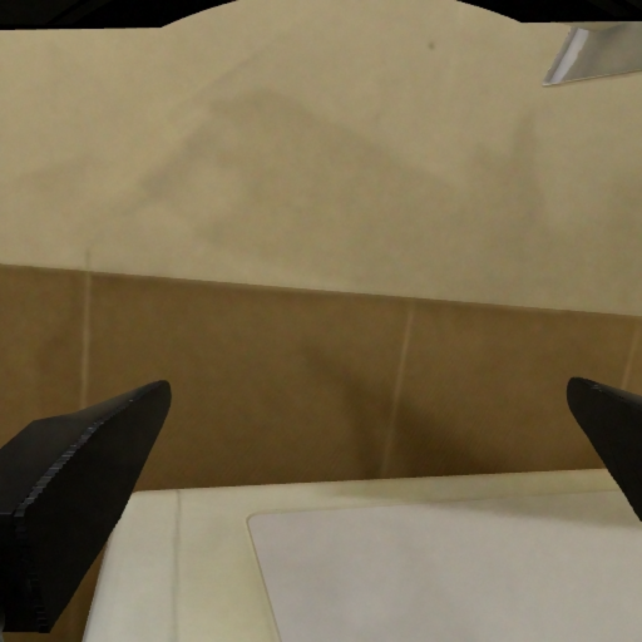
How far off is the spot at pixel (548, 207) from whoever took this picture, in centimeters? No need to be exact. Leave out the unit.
54
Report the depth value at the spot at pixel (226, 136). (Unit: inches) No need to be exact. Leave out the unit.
17
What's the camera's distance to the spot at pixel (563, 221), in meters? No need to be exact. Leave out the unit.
0.55
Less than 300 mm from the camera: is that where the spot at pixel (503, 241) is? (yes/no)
no
